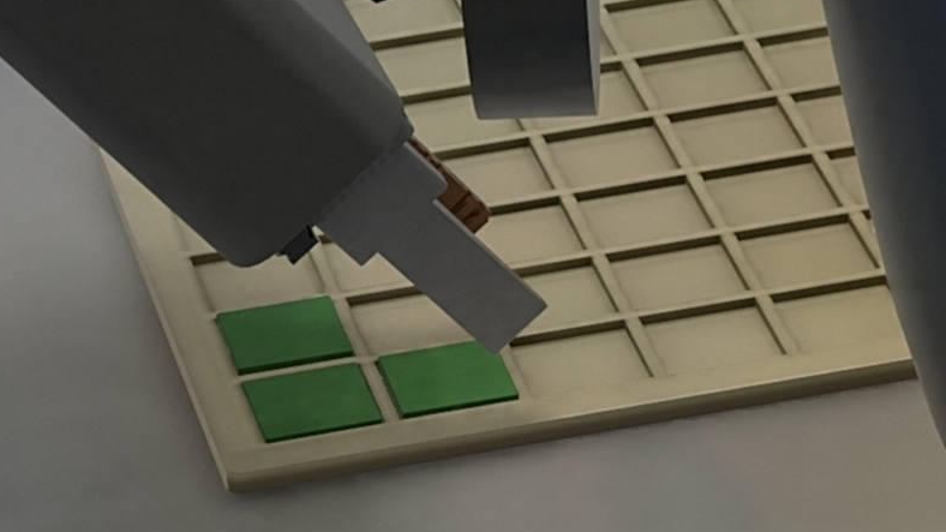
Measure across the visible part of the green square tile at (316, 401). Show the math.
Actual size ≈ 2.5 cm
Edges: (252, 413), (369, 392)
Size in the image = √((369 − 252)² + (413 − 392)²) = 119 px
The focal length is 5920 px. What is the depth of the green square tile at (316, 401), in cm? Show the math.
Depth = focal length × actual size / size in the image = 5920 × 2.5 / 119 = 124.4 cm
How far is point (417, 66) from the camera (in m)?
1.38
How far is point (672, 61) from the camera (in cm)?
137.3
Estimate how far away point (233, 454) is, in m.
1.24
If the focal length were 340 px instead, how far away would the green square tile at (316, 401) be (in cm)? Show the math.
Depth = focal length × actual size / size in the image = 340 × 2.5 / 119 = 7.1 cm
